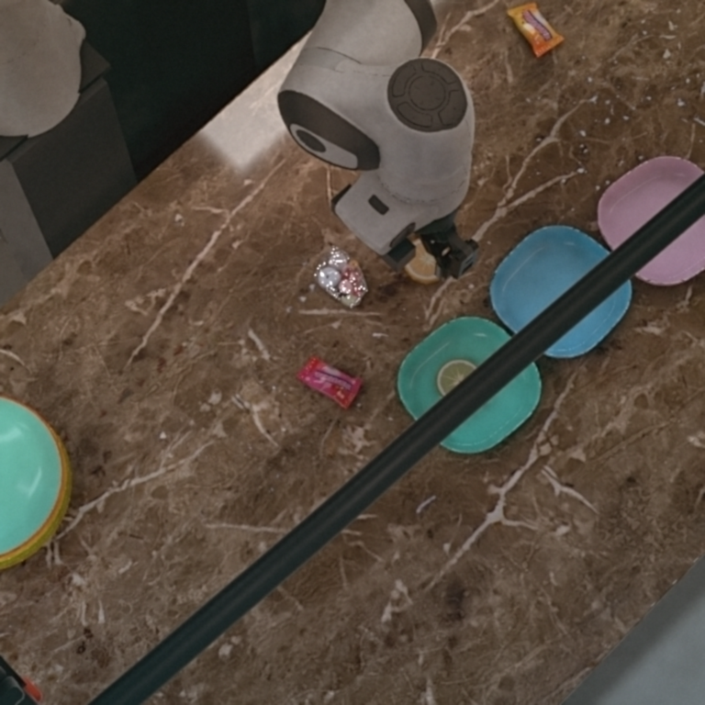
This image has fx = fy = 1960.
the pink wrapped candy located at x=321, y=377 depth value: 202 cm
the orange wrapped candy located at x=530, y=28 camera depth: 215 cm
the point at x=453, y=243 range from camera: 190 cm
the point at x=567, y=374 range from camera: 203 cm
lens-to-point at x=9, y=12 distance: 192 cm
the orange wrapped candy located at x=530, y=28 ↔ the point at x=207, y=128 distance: 37 cm
